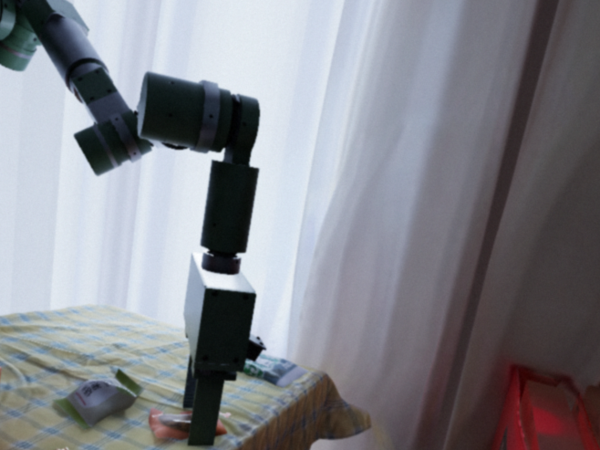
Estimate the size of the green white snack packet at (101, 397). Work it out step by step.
Actual size ≈ 7.3 cm
Endpoints: (68, 414), (134, 381)
Size in pixels = √((134 − 68)² + (414 − 381)²) = 74 px
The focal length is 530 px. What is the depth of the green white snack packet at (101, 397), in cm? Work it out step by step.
Distance = focal length × actual size ÷ size in pixels = 530 × 7.3 ÷ 74 = 52.3 cm
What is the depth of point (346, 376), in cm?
81.0
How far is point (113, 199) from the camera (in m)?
1.23
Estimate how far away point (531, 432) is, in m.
0.56
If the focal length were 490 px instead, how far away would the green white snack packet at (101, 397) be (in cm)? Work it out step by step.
Distance = focal length × actual size ÷ size in pixels = 490 × 7.3 ÷ 74 = 48.3 cm
